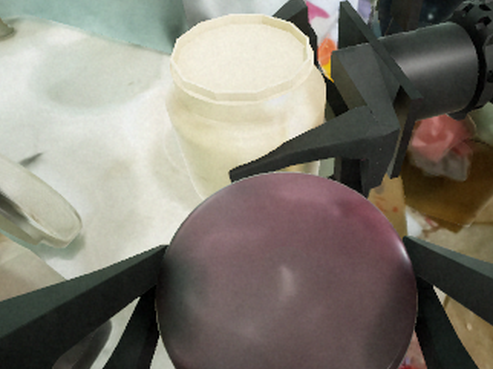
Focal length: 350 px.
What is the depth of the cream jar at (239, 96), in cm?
18.5
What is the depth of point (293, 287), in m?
0.104
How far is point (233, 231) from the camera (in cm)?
11.6
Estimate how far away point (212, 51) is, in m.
0.191
